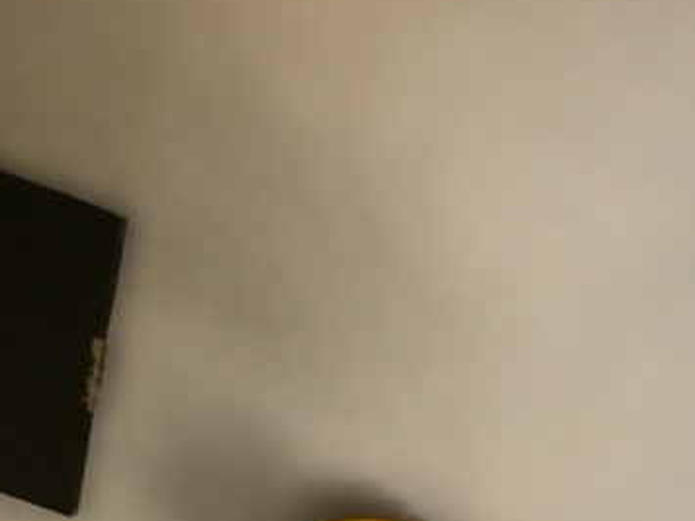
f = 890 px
The image puts the point at (404, 516) at a depth of 245 millimeters.
The point at (267, 10) sits 255 millimeters from the camera.
The estimated distance from the point at (300, 335) to the point at (335, 404) is 22 millimeters.
The camera is separated from the point at (327, 116) by 249 millimeters.
